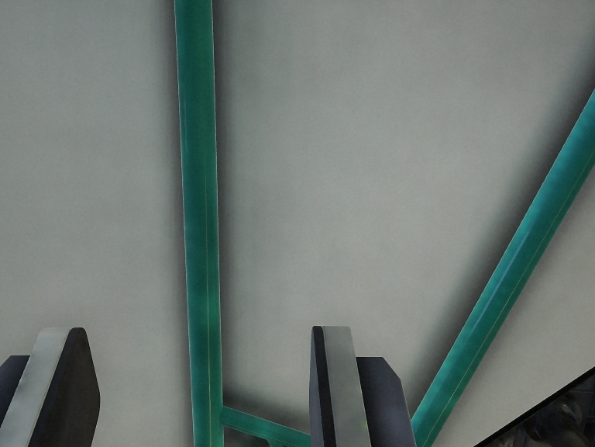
pixel column 436, row 312 depth value	6.5 inches
camera depth of pixel column 221, row 327	6.4 inches
viewer distance to pixel column 548, row 233	5.8 inches
